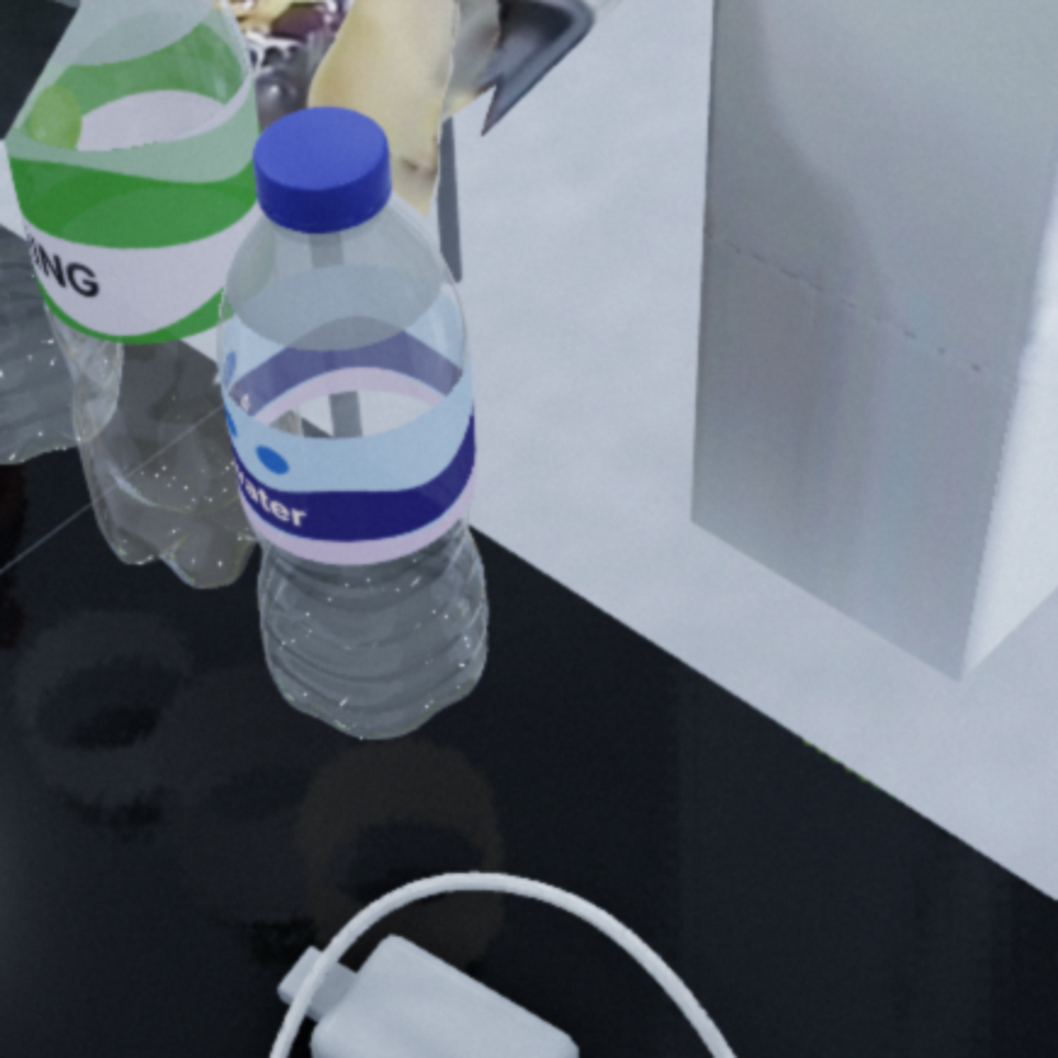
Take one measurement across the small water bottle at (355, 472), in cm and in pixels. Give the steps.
Physical span ≈ 6.0 cm
Edges: (238, 488), (476, 456)
Span in pixels = sqrt((476 - 238)^2 + (488 - 456)^2) = 240 px
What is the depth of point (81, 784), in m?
0.580
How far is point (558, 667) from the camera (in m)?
0.591
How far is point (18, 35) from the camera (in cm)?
21.6
